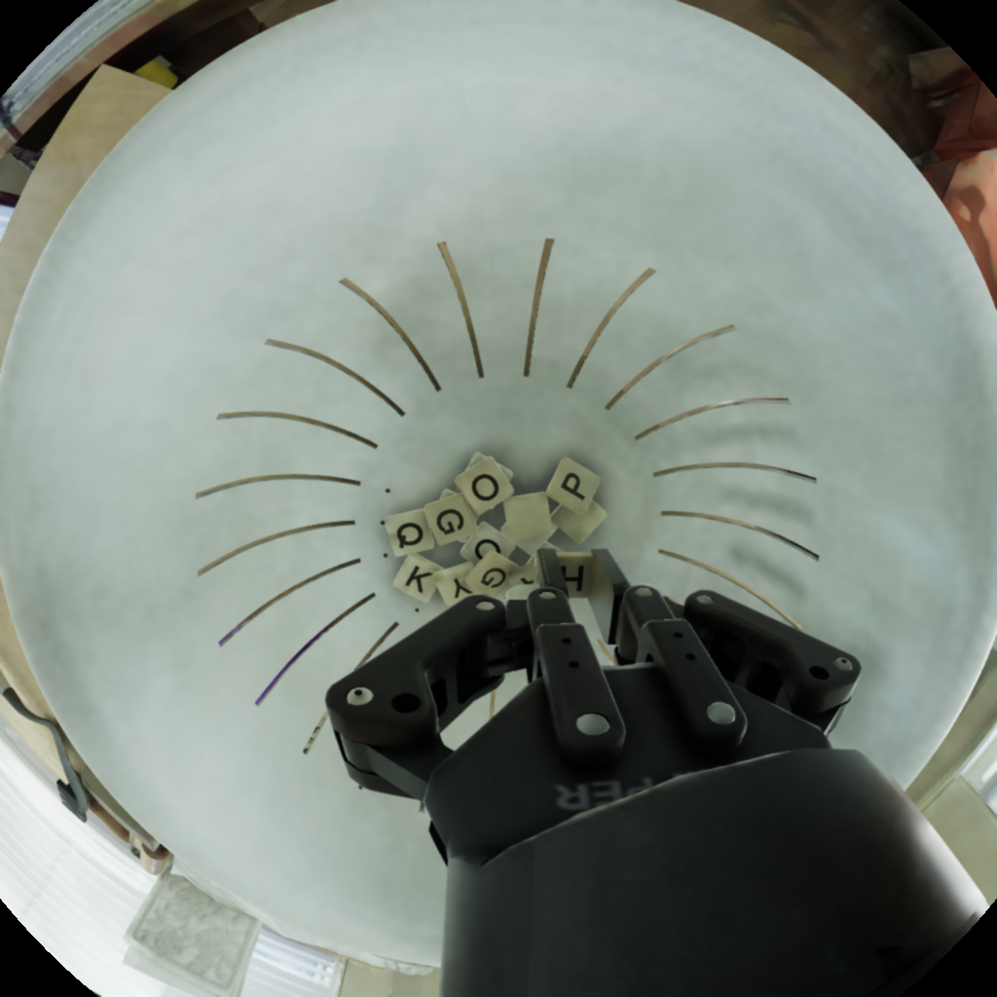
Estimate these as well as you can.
To point directly at the blank tile at pixel (520, 519), which way does the arm need to shift in the wrist camera view, upward or downward? Answer: Going by the hand-eye camera, the hand must shift toward the blank tile at pixel (520, 519) up.
Would you say the blank tile at pixel (520, 519) is left or right of the gripper? Answer: From the hand's current position, the blank tile at pixel (520, 519) is to the left.
